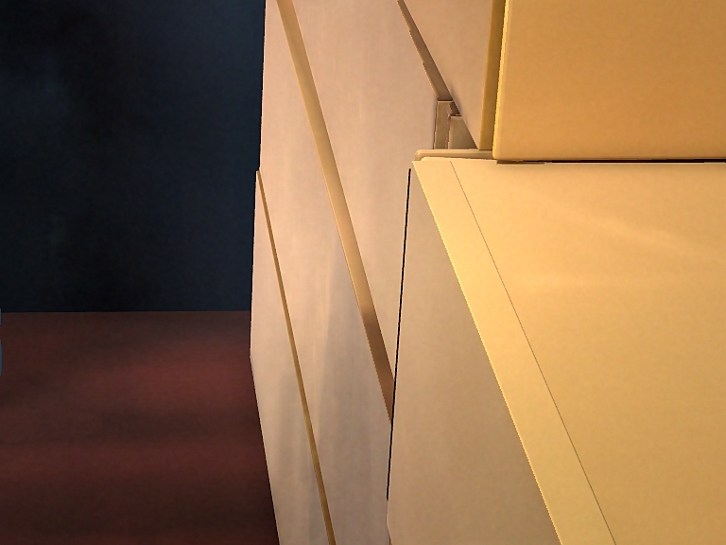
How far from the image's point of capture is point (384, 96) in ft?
1.257

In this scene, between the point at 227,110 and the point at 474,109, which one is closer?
the point at 474,109

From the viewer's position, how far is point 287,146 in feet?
1.738

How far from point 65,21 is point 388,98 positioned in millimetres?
264

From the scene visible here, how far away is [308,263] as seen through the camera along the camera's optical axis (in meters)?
0.484

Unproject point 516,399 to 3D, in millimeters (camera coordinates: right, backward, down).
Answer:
(18, -240, 15)

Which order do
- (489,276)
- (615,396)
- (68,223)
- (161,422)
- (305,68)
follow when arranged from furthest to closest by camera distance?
(68,223), (161,422), (305,68), (489,276), (615,396)

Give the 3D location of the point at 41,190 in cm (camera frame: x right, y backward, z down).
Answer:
(-10.0, -64.4, -2.5)

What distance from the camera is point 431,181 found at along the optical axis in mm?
296

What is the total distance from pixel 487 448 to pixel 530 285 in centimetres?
2.7

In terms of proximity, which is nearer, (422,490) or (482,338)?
(482,338)

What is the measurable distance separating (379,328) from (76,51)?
10.39 inches

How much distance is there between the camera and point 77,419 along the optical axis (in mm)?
602

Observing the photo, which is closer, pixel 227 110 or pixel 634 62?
pixel 634 62

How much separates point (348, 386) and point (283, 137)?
141 mm

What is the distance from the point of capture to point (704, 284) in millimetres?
271

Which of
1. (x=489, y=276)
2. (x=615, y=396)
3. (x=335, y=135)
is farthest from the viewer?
(x=335, y=135)

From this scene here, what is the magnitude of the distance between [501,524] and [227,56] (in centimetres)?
40.5

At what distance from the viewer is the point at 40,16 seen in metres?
0.620

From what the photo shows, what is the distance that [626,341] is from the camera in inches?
10.06

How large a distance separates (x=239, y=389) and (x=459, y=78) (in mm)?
315

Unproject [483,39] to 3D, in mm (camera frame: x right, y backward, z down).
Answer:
(18, -302, -34)

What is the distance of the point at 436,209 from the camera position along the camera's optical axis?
28.7cm
